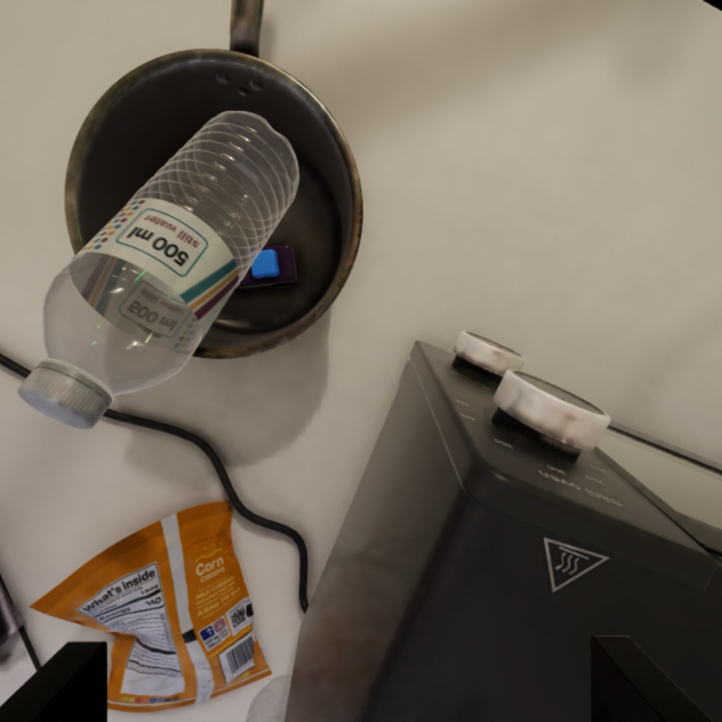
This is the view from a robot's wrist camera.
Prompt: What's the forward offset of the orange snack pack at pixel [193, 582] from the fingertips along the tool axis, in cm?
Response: around 23.0 cm

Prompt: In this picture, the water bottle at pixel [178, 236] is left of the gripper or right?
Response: left

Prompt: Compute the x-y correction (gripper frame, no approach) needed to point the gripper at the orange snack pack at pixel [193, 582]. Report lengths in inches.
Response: left 4.7 in, then down 3.8 in

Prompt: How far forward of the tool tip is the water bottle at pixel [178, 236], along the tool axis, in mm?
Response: around 97 mm

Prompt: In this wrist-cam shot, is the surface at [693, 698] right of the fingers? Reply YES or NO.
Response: YES

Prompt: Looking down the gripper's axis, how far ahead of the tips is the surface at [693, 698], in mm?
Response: around 36 mm

